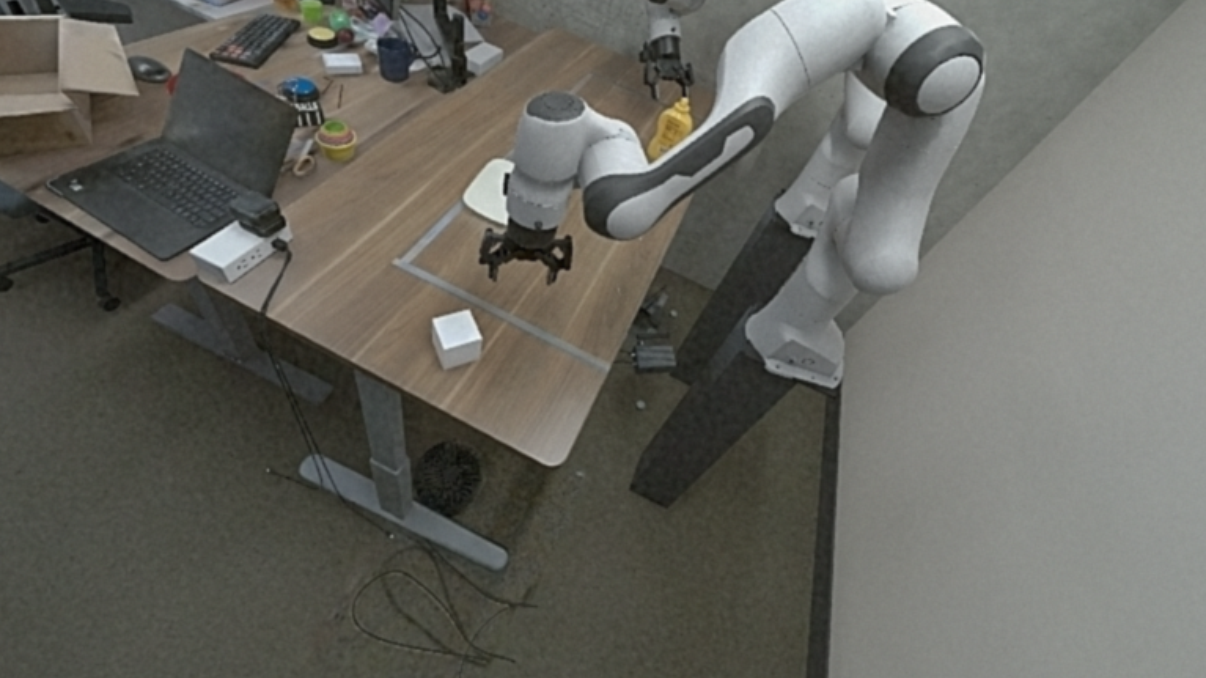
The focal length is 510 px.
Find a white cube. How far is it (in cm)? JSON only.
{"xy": [447, 337], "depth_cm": 85.4}
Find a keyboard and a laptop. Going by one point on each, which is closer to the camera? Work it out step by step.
Keyboard: pixel (258, 51), depth ≈ 140.8 cm
Laptop: pixel (224, 136), depth ≈ 109.6 cm
Compare the depths: 109.6 < 140.8
Closer: laptop
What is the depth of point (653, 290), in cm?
228.6
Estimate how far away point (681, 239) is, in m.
2.318
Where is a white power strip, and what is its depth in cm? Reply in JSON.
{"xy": [244, 255], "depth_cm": 89.3}
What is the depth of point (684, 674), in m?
1.415
